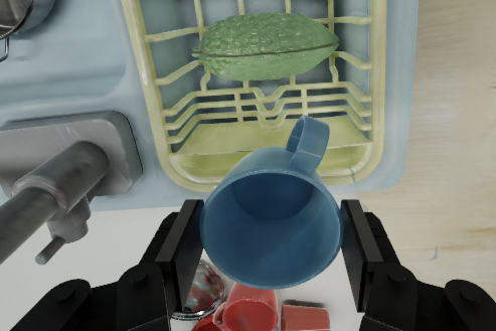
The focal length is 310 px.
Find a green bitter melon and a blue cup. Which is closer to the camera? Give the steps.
Green bitter melon: at (279, 37), depth ≈ 19.6 cm
Blue cup: at (276, 198), depth ≈ 16.9 cm
Comparison: 16.9 < 19.6
Closer: blue cup
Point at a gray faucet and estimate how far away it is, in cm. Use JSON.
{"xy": [93, 154], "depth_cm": 17.9}
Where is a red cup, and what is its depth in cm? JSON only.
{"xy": [252, 310], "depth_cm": 37.0}
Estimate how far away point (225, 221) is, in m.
0.15
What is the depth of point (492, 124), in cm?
28.8
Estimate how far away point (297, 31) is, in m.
0.20
